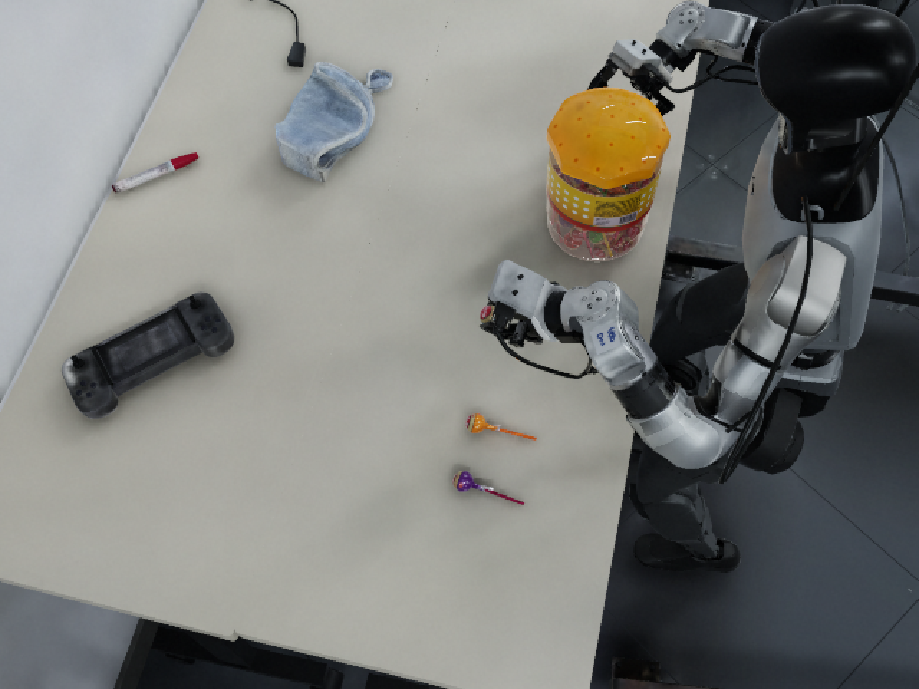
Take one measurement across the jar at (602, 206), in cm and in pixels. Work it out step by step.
Physical span ≈ 13.4 cm
Edge pixels: (547, 200), (648, 211)
Span in the image = sqrt((648 - 547)^2 + (211 - 200)^2) = 102 px
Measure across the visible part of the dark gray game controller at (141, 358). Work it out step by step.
Physical span ≈ 21.6 cm
Edge pixels: (71, 394), (225, 317)
Span in the image = sqrt((225 - 71)^2 + (394 - 317)^2) = 172 px
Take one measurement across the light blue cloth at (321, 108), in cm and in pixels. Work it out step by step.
Physical span ≈ 12.7 cm
Edge pixels: (297, 93), (366, 137)
Span in the image = sqrt((366 - 297)^2 + (137 - 93)^2) = 82 px
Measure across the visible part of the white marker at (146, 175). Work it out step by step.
Physical span ≈ 9.2 cm
Edge pixels: (113, 189), (172, 165)
Span in the image = sqrt((172 - 113)^2 + (189 - 165)^2) = 64 px
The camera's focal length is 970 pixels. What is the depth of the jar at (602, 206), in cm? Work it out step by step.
Distance from the camera = focal length * physical span / span in the image = 970 * 13.4 / 102 = 127.4 cm
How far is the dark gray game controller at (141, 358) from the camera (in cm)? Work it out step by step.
Distance from the camera = focal length * physical span / span in the image = 970 * 21.6 / 172 = 121.8 cm
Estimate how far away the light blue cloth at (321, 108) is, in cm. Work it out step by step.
Distance from the camera = focal length * physical span / span in the image = 970 * 12.7 / 82 = 150.2 cm
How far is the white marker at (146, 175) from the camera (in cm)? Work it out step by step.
Distance from the camera = focal length * physical span / span in the image = 970 * 9.2 / 64 = 139.4 cm
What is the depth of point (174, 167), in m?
1.448
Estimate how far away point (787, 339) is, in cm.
90.3
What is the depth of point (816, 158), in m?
0.989
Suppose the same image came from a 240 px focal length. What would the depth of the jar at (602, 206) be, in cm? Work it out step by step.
Distance from the camera = focal length * physical span / span in the image = 240 * 13.4 / 102 = 31.5 cm
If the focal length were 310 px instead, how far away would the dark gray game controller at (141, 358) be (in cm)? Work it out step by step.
Distance from the camera = focal length * physical span / span in the image = 310 * 21.6 / 172 = 38.9 cm
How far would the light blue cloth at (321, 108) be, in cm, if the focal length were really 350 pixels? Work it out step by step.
Distance from the camera = focal length * physical span / span in the image = 350 * 12.7 / 82 = 54.2 cm
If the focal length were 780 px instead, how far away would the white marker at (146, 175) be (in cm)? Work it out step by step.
Distance from the camera = focal length * physical span / span in the image = 780 * 9.2 / 64 = 112.1 cm
